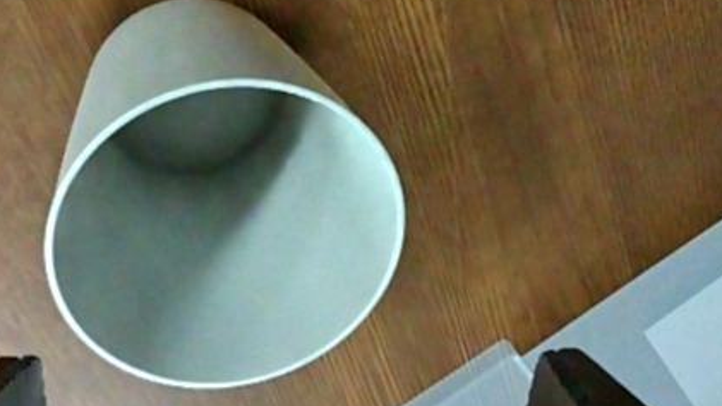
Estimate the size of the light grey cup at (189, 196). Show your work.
Actual size ≈ 8.1 cm
Edge pixels: (84, 91), (335, 342)
Apparent size = sqrt((335 - 84)^2 + (342 - 91)^2) = 355 px
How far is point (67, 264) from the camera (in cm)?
22.1
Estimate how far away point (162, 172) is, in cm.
29.4
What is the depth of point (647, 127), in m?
0.332
